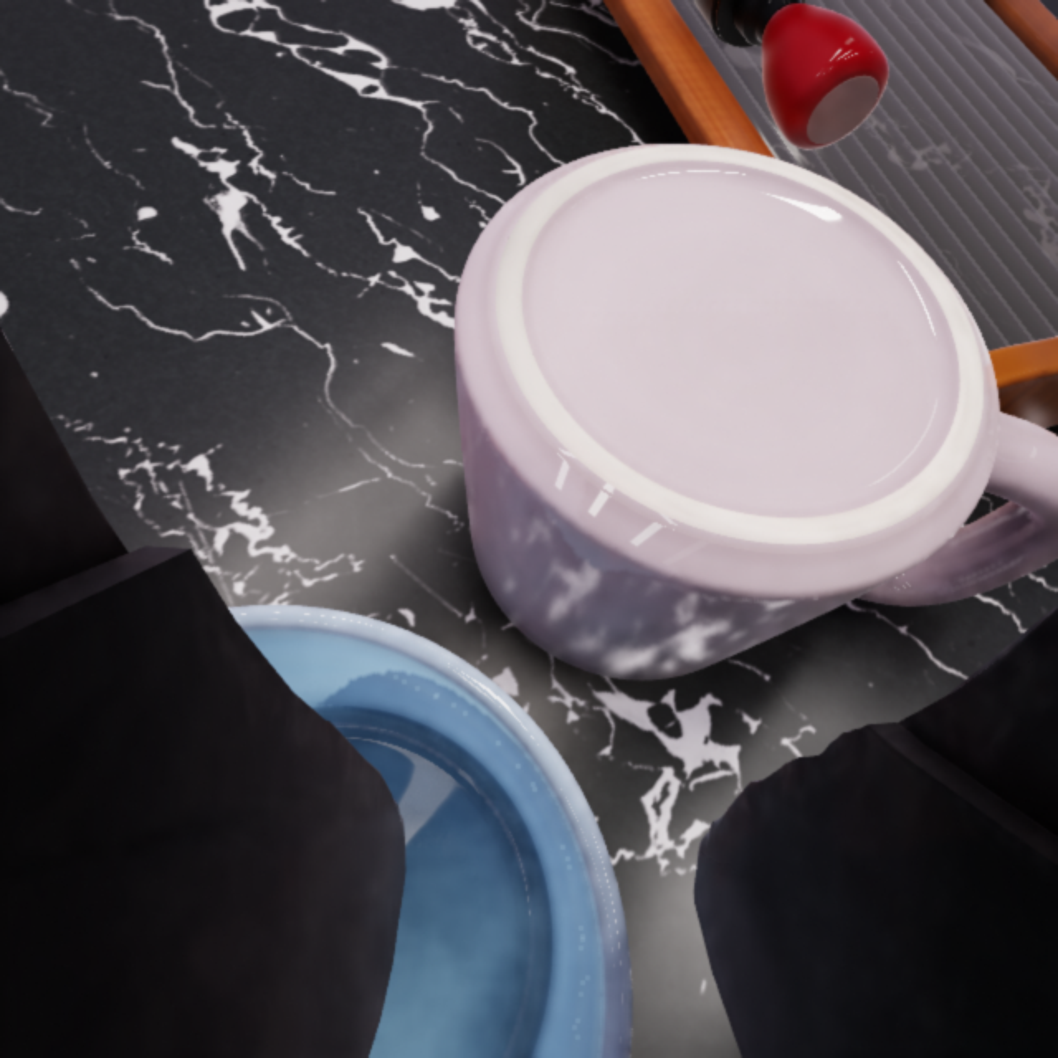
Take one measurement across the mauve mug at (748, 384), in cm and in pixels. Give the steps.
Physical size ~ 9.9 cm
Endpoints: (463, 462), (975, 323)
Apparent size = sqrt((975 - 463)**2 + (462 - 323)**2) = 531 px
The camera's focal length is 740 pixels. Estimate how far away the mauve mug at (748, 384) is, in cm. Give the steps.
Depth = focal length * physical size / apparent size = 740 * 9.9 / 531 = 13.8 cm
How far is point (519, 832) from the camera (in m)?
0.16
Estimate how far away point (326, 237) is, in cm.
24.5
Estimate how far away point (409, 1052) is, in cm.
14.5
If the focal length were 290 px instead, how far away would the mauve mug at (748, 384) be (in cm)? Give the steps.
Depth = focal length * physical size / apparent size = 290 * 9.9 / 531 = 5.4 cm
